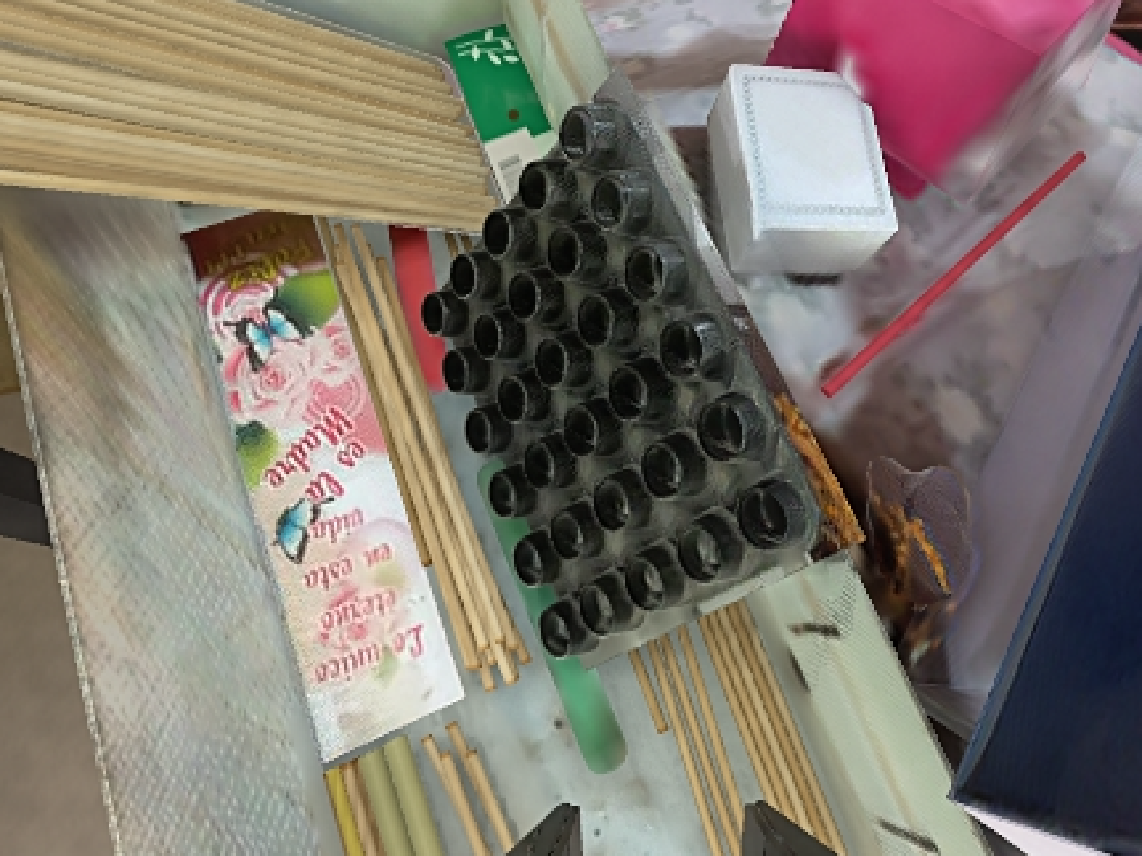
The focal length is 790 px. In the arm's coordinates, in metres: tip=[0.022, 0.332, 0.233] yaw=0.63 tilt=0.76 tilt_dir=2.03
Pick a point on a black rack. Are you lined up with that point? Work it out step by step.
Black rack: at (650, 417)
Spot straight below the gripper: (578, 713)
Offset right in the image ≈ 0.011 m
Offset up in the image ≈ 0.073 m
Image right, in the arm's axes = (cos(yaw), sin(yaw)) = (cos(0.63), sin(0.63)) = (0.808, 0.589)
Image up, in the arm's axes = (-sin(yaw), cos(yaw)) = (-0.589, 0.808)
Move = offset right × image right + offset up × image up = 0.011 × (0.808, 0.589) + 0.073 × (-0.589, 0.808) = (-0.034, 0.065) m
Goal = tip + move = (0.022, 0.332) + (-0.034, 0.065) = (-0.012, 0.397) m
Length of the move = √((-0.034)² + 0.065²) = 0.073 m
Lined up (within 0.02 m)? 0.073 ≥ 0.02, so no
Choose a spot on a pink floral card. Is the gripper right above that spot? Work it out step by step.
Pink floral card: at (343, 510)
Spot straight below the gripper: (578, 713)
Offset right in the image ≈ -0.077 m
Offset up in the image ≈ 0.060 m
Image right, in the arm's axes = (cos(yaw), sin(yaw)) = (cos(0.63), sin(0.63)) = (0.808, 0.589)
Image up, in the arm's axes = (-sin(yaw), cos(yaw)) = (-0.589, 0.808)
Move = offset right × image right + offset up × image up = -0.077 × (0.808, 0.589) + 0.060 × (-0.589, 0.808) = (-0.098, 0.003) m
Goal = tip + move = (0.022, 0.332) + (-0.098, 0.003) = (-0.076, 0.335) m
Length of the move = √((-0.098)² + 0.003²) = 0.098 m
Lined up (within 0.02 m)? 0.098 ≥ 0.02, so no
